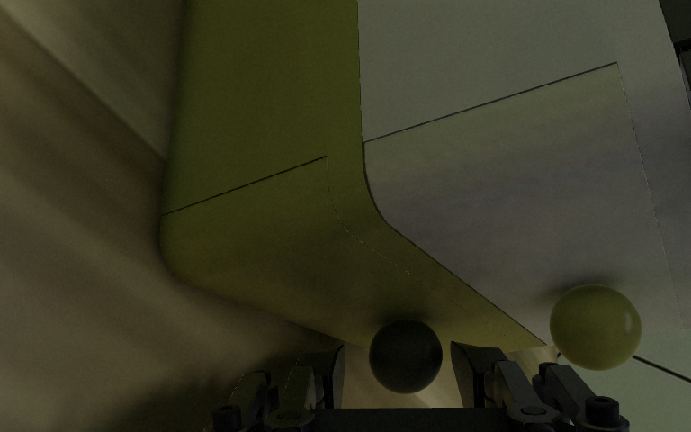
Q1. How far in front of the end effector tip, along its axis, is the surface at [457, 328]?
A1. Estimated 0.013 m.

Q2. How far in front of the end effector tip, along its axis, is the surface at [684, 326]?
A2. Estimated 0.028 m.

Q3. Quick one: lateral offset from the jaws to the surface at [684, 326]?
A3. 0.126 m right or so.

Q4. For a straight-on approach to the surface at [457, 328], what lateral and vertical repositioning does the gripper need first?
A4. Approximately 0.026 m right and 0.006 m up.

